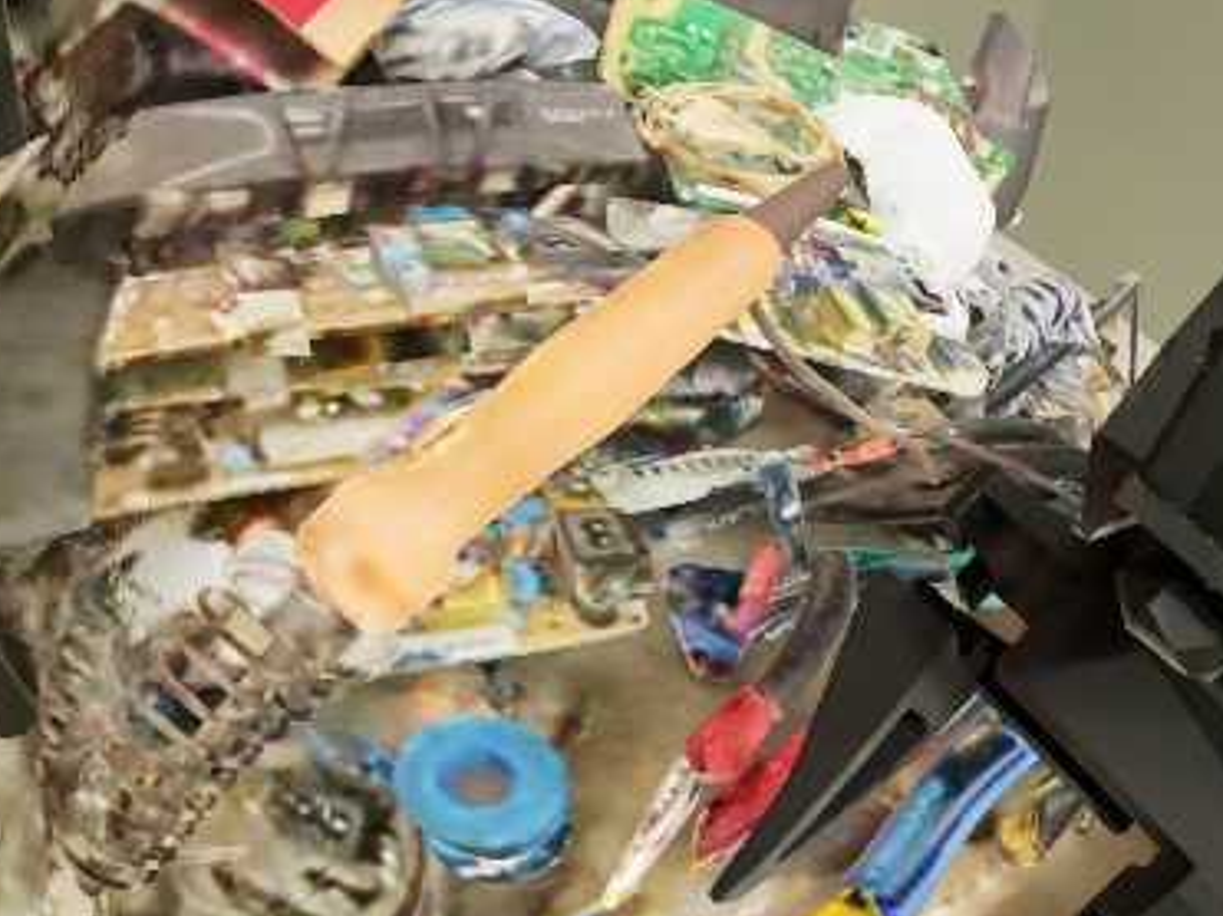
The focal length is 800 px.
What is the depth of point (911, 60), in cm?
40.8
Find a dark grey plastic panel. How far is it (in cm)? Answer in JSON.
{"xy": [295, 149], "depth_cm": 22.7}
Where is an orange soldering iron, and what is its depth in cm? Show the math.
Pixel: (400, 548)
Opposite edges: (326, 598), (747, 207)
Size in the image = sqrt((747 - 326)^2 + (598 - 207)^2) = 575 px
Real size ≈ 11.4 cm
Distance from the camera = focal length * real size / size in the image = 800 * 11.4 / 575 = 15.9 cm
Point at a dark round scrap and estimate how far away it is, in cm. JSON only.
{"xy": [291, 868], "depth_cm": 20.9}
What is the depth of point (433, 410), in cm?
25.2
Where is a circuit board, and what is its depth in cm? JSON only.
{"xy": [357, 288], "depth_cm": 23.6}
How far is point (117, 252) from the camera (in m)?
0.233
